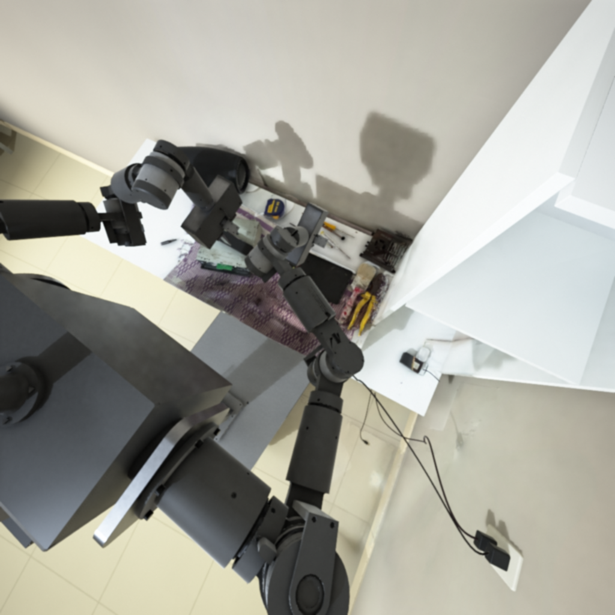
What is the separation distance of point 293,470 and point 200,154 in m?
0.89

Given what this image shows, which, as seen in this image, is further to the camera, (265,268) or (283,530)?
(265,268)

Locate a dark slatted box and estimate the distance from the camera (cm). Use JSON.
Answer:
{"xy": [380, 245], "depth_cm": 80.7}

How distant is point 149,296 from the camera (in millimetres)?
1627

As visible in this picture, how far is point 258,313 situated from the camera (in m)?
0.82

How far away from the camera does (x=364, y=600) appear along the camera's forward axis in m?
1.10

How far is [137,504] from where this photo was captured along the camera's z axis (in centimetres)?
29.3

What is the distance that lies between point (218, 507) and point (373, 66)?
2.214ft

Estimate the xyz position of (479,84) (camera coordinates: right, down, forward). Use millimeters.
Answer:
(252, -326, 376)

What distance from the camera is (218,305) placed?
83.3 cm

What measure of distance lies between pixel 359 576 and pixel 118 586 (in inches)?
48.35

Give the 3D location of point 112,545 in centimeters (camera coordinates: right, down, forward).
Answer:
(-102.6, 125.1, 135.5)

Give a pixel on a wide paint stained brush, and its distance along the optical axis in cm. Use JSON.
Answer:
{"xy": [360, 285], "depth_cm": 80.7}

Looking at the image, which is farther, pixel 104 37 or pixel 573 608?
pixel 104 37

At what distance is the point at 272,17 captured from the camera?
42.6cm

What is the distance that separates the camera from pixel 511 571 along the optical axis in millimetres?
555

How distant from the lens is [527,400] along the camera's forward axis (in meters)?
0.70

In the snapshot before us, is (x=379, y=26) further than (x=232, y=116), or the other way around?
(x=232, y=116)

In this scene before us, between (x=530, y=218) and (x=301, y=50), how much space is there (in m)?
0.53
